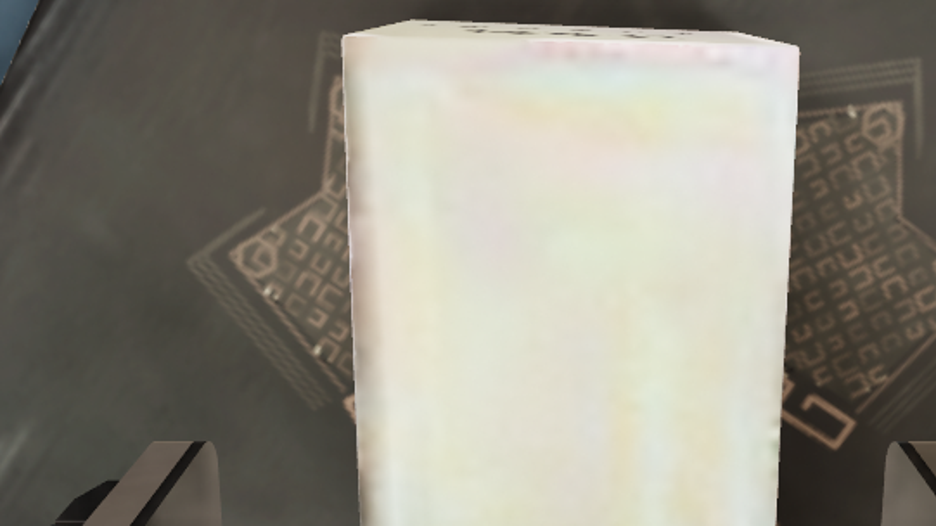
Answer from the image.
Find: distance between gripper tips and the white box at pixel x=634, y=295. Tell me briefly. The white box sits 2.8 cm from the gripper's fingertips.
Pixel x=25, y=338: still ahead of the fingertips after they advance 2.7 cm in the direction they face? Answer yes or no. Yes.
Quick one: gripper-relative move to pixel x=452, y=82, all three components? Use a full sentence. Relative to the jaws and in their own frame, pixel x=452, y=82 is 1.3 cm left, 5.4 cm up and 0.5 cm forward.
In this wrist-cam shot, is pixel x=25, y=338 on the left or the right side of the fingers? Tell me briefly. To grasp pixel x=25, y=338, the jaws have to slide left.
